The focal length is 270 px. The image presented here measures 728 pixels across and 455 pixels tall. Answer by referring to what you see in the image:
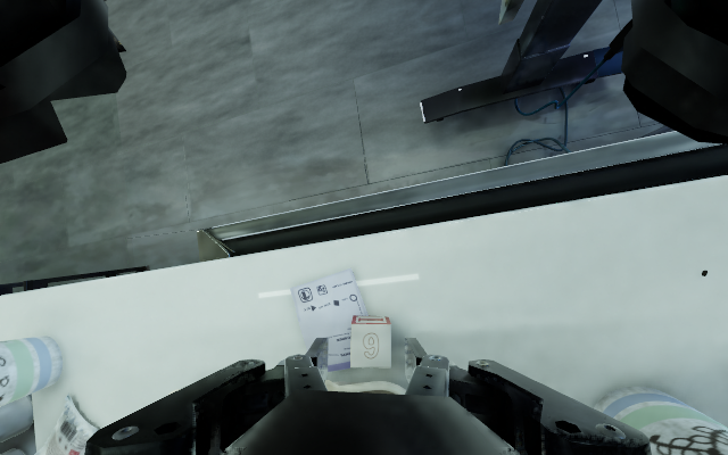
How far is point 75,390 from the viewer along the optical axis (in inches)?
12.30

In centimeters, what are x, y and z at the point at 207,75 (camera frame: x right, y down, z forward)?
(-77.4, -75.2, 134.5)

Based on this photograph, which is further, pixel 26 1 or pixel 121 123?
pixel 121 123

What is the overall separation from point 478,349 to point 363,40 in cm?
128.2

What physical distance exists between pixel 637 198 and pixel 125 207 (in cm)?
196.7

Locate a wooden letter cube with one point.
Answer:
[365, 336]

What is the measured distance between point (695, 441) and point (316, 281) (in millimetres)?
226

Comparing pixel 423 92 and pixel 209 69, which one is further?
pixel 209 69

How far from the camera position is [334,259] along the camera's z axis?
9.12 inches

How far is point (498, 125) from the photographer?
99.6 centimetres

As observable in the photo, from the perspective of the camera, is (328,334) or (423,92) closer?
(328,334)

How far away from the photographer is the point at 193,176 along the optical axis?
1358 mm

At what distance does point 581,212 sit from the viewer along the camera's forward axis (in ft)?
0.608

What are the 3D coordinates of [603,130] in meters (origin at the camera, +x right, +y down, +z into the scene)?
(0.803, -0.326, 0.912)

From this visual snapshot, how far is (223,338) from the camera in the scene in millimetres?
260

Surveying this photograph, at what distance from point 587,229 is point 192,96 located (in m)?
1.692

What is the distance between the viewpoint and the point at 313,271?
9.32 inches

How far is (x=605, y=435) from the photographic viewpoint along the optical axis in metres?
0.067
